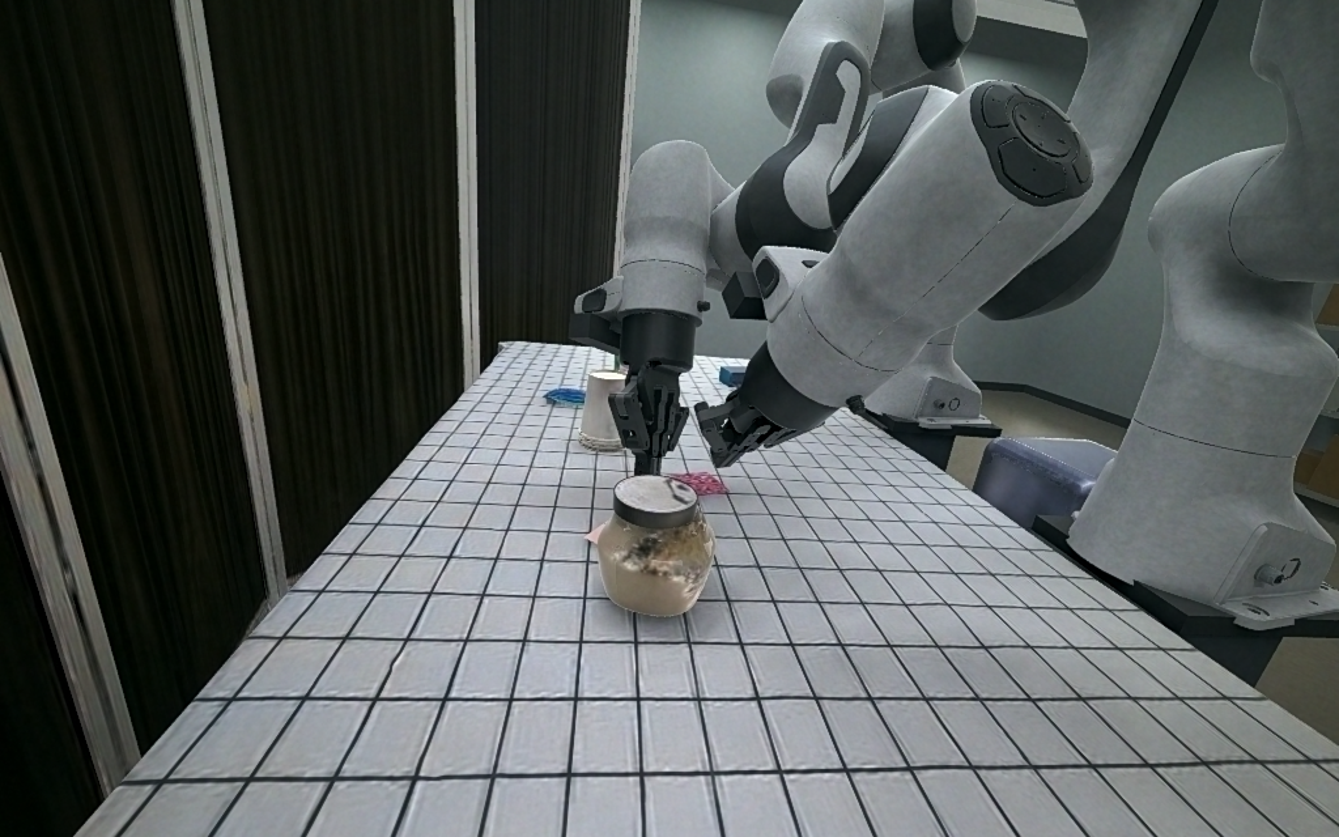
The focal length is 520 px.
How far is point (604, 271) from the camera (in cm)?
168.5
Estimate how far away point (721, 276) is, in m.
0.55
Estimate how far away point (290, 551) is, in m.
1.18
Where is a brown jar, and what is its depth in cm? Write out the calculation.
Position in the image: (674, 563)
Endpoints: (598, 568), (713, 557)
Size in the image = sqrt((713 - 598)**2 + (568 - 557)**2) = 116 px
Physical size ~ 8.6 cm
Distance = focal length * physical size / size in the image = 520 * 8.6 / 116 = 38.6 cm
